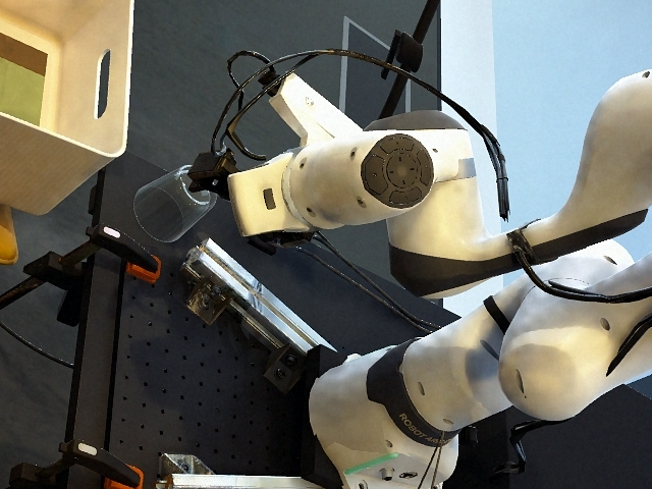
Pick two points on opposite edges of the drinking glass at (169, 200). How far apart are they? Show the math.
True span ≈ 7.1 cm
Edges: (153, 181), (192, 225)
Span in pixels = √((192 − 153)² + (225 − 181)²) = 59 px
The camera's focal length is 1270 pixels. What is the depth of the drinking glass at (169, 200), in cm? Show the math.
Distance = focal length × true span ÷ span in pixels = 1270 × 7.1 ÷ 59 = 152.8 cm
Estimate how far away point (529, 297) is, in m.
1.309
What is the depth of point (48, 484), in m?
1.337
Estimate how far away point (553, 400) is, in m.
1.230
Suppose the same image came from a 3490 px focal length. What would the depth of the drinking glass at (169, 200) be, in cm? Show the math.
Distance = focal length × true span ÷ span in pixels = 3490 × 7.1 ÷ 59 = 420.0 cm
